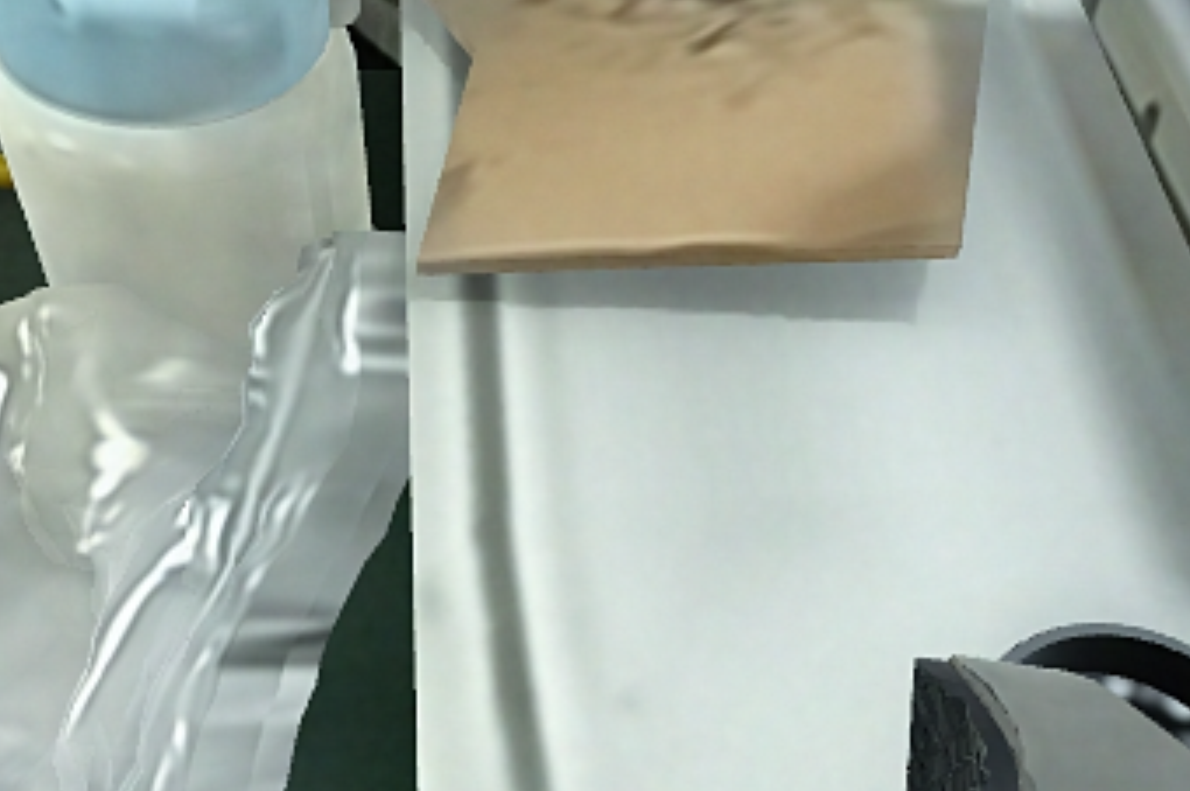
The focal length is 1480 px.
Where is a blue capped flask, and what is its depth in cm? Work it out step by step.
Location: (288, 155)
Edges: (17, 190), (366, 186)
Span in the image = sqrt((366 - 17)^2 + (190 - 186)^2) = 349 px
Actual span ≈ 7.5 cm
Distance = focal length * actual span / span in the image = 1480 * 7.5 / 349 = 31.8 cm
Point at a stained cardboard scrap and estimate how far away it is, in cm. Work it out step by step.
Location: (698, 26)
Edges: (437, 17), (986, 11)
Span in the image = sqrt((986 - 437)^2 + (17 - 11)^2) = 549 px
Actual span ≈ 10.8 cm
Distance = focal length * actual span / span in the image = 1480 * 10.8 / 549 = 29.1 cm
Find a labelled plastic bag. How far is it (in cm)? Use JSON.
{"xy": [71, 547], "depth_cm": 32.5}
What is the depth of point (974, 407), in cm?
24.6
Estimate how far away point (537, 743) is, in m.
0.20
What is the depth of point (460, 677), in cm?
20.7
